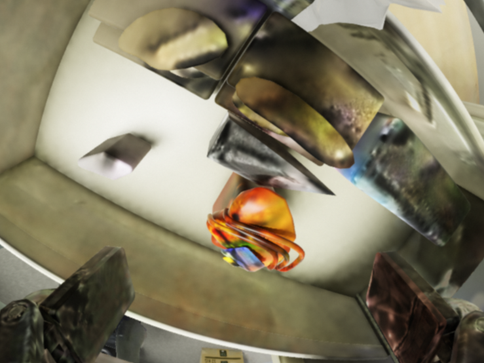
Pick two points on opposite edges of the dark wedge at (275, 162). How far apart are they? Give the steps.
Real span ≈ 4.6 cm
Endpoints: (263, 185), (284, 148)
Span in pixels = √((284 − 263)² + (185 − 148)²) = 43 px
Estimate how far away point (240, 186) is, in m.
0.259
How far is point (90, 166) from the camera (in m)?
0.209
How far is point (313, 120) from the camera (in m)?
0.185
